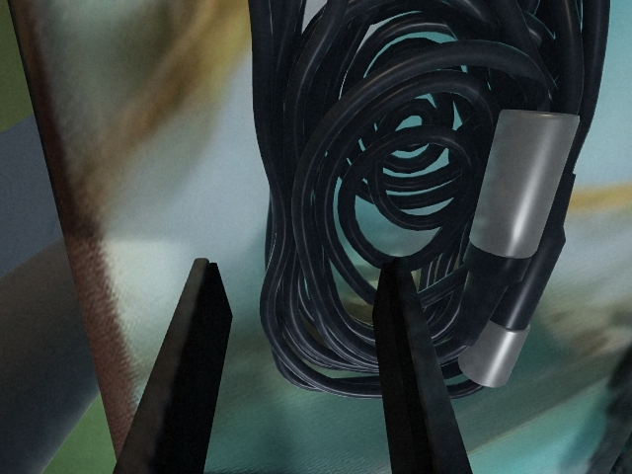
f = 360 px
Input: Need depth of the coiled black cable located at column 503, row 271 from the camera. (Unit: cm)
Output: 10.0
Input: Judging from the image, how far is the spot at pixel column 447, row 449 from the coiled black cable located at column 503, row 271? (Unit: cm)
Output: 5.2
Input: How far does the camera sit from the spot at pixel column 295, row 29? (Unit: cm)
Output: 11.2
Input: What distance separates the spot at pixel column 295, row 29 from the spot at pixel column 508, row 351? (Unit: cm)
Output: 12.6
